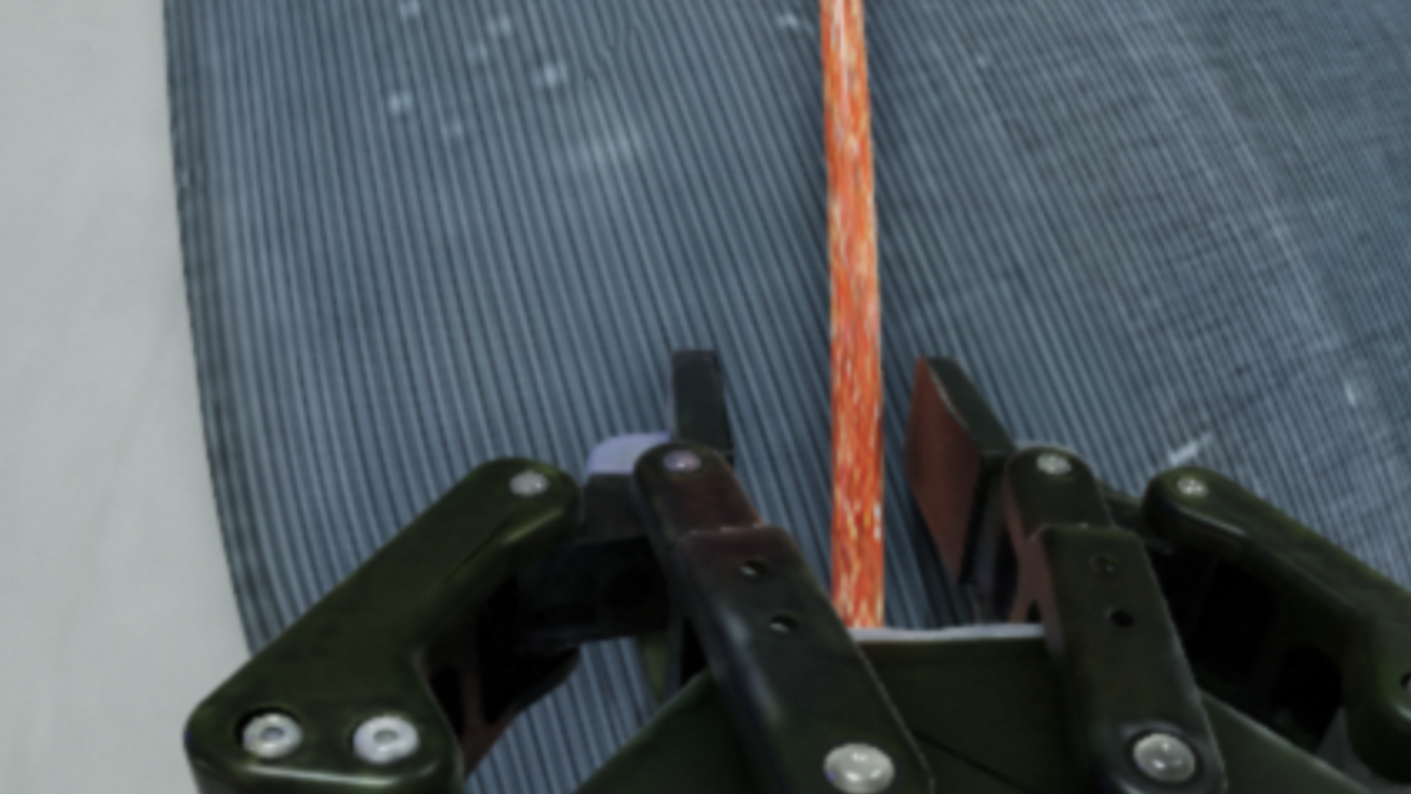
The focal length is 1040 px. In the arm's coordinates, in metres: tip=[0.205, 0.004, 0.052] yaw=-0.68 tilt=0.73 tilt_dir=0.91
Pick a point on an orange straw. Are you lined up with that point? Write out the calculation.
Orange straw: at (852, 71)
Where the gripper would land, going straight down: (809, 412)
Error right in the picture ≈ 0.008 m
Error up in the picture ≈ 0.066 m
Picture right, in the arm's axes = (cos(yaw), sin(yaw)) = (cos(-0.68), sin(-0.68)) = (0.778, -0.629)
Picture up, in the arm's axes = (-sin(yaw), cos(yaw)) = (0.629, 0.778)
Move = error right × picture right + error up × picture up = 0.008 × (0.778, -0.629) + 0.066 × (0.629, 0.778) = (0.048, 0.046) m
Goal = tip + move = (0.205, 0.004) + (0.048, 0.046) = (0.253, 0.050) m
Length of the move = √(0.048² + 0.046²) = 0.066 m
Lined up (within 0.02 m)? 0.066 ≥ 0.02, so no
